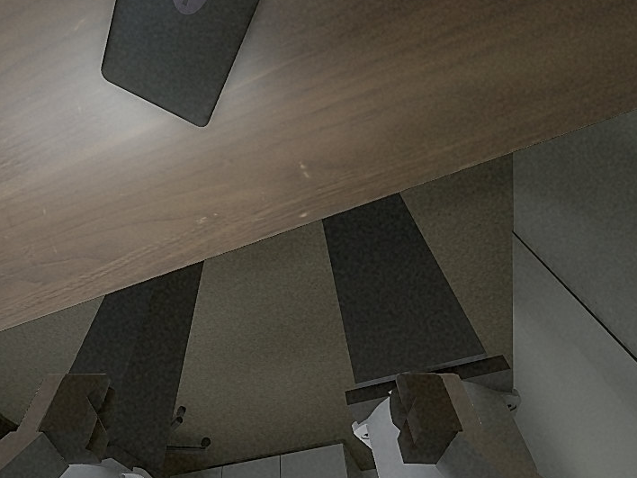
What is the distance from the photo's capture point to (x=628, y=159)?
82.9 centimetres

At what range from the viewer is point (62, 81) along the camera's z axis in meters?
0.218

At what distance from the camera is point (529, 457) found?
38.1 centimetres

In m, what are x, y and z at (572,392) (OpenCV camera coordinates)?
(0.842, 0.525, 1.377)

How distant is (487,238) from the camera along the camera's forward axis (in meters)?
1.457

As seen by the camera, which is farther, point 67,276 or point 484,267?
point 484,267

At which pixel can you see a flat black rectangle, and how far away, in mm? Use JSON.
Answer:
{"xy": [173, 24], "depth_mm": 208}

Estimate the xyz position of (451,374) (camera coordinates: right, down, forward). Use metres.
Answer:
(0.034, 0.036, 0.102)

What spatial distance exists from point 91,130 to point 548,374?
5.719 feet

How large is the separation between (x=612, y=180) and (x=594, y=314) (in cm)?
41.0

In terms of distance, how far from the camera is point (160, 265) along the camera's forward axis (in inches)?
11.90

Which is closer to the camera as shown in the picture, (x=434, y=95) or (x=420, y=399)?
(x=420, y=399)

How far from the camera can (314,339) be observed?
169.0 cm

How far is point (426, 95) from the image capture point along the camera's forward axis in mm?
254

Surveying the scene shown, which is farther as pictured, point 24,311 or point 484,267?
point 484,267

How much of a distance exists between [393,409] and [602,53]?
25.2 centimetres

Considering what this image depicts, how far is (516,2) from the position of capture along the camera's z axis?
0.762 feet

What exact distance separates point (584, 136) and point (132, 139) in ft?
3.216
